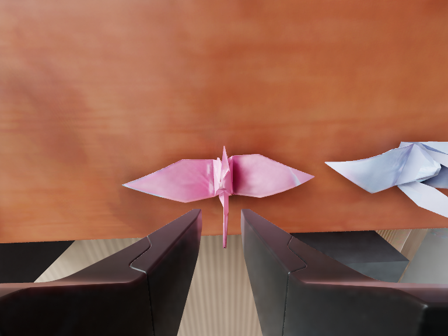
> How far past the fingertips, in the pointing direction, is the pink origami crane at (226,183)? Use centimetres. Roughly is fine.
roughly 3 centimetres
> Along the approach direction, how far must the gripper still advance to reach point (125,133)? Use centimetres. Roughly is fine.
roughly 4 centimetres
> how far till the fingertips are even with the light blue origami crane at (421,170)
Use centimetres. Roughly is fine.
roughly 3 centimetres
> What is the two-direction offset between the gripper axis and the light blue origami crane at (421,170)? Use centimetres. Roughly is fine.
14 centimetres right; 2 centimetres up
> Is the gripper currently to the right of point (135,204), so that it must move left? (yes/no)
yes
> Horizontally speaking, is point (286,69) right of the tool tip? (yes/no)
yes
